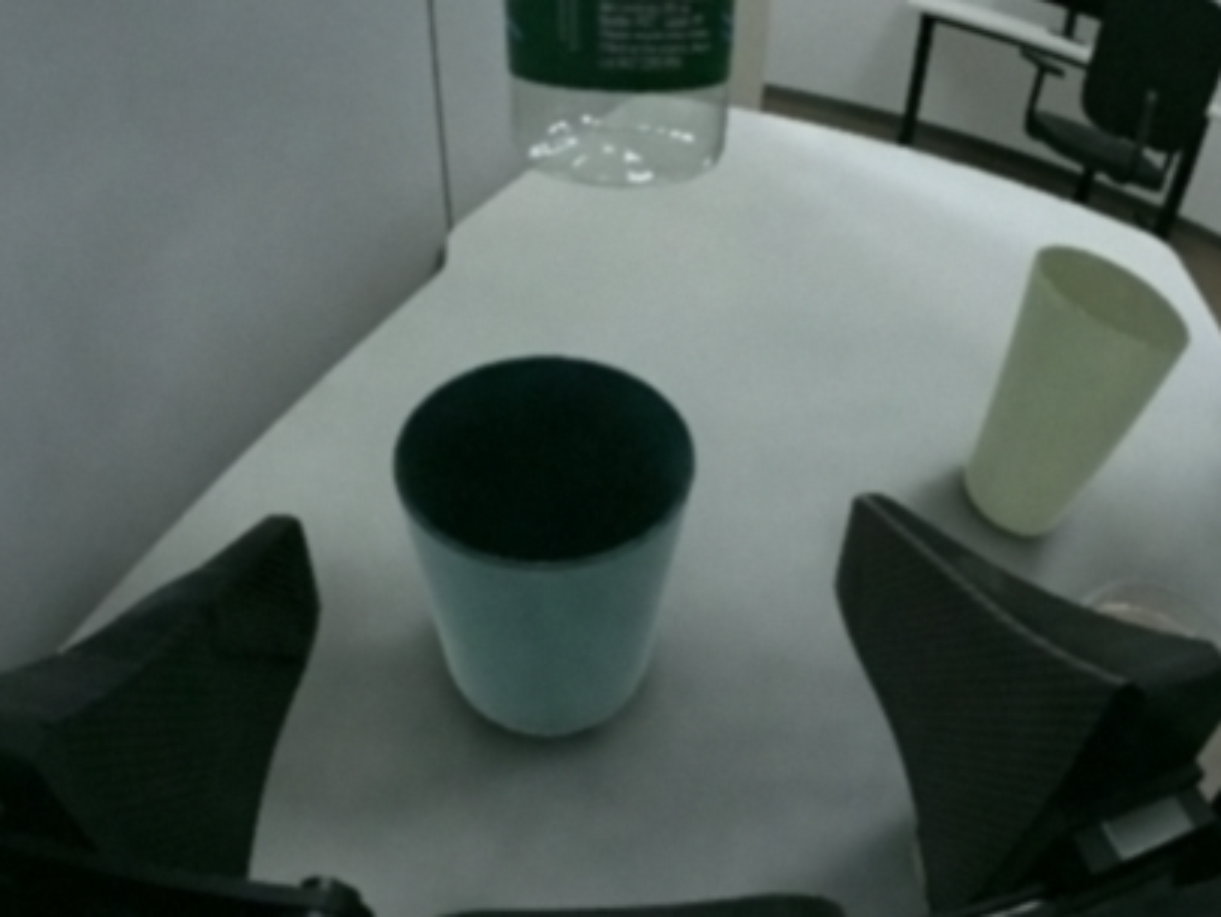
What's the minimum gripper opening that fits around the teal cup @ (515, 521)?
About 6.0 centimeters
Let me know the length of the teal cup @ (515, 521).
About 11.0 centimeters
